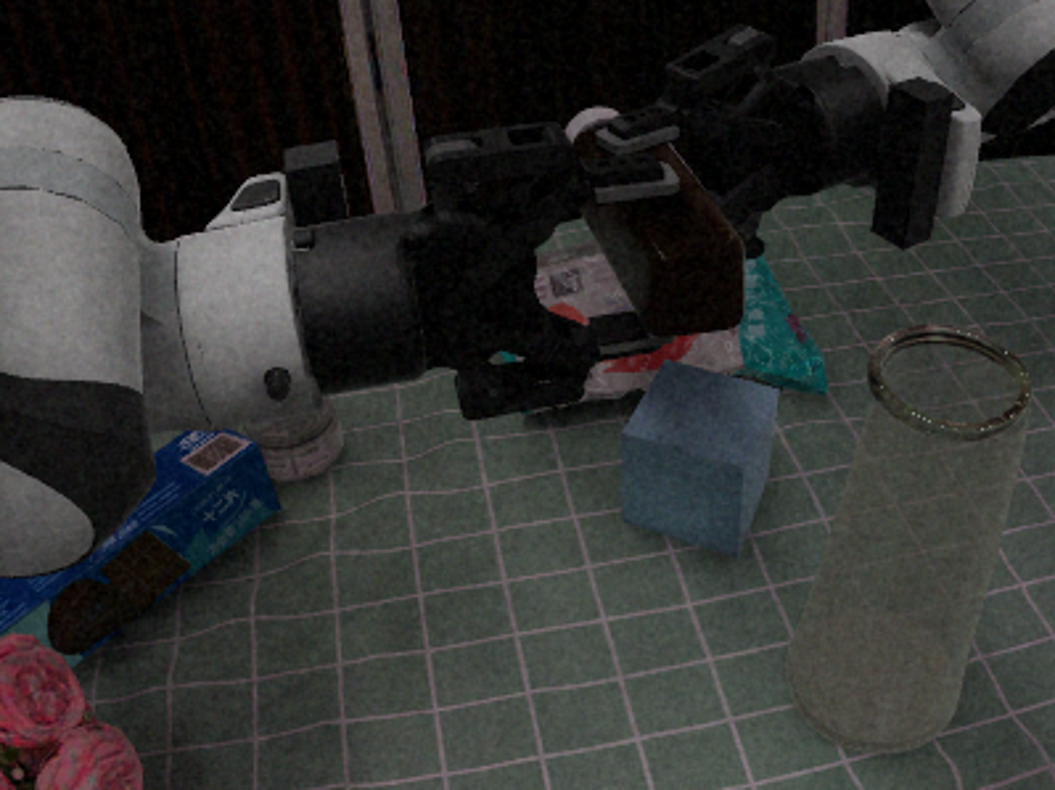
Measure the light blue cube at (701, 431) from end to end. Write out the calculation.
True span ≈ 10.0 cm
Edges: (669, 535), (720, 372)
Span in the image = √((720 - 669)² + (535 - 372)²) = 171 px
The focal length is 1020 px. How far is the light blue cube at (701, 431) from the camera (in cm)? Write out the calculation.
Distance from the camera = focal length × true span / span in the image = 1020 × 10.0 / 171 = 59.6 cm
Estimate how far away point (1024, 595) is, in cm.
53.3
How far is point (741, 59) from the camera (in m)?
0.47
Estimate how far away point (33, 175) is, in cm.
31.5
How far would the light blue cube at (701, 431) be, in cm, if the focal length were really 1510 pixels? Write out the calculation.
Distance from the camera = focal length × true span / span in the image = 1510 × 10.0 / 171 = 88.3 cm
